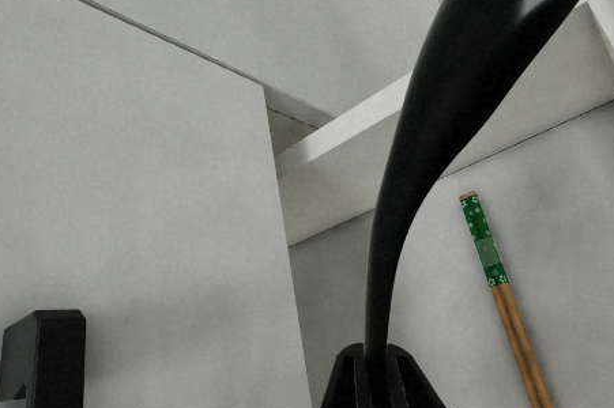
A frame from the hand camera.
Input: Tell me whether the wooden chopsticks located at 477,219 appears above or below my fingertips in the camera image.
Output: The wooden chopsticks located at 477,219 appears above the fingertips in the camera image.
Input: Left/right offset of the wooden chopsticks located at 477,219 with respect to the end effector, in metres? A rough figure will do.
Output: 0.09 metres to the right, more or less.
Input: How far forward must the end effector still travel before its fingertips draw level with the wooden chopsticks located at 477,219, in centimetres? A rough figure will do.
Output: 21 centimetres more.
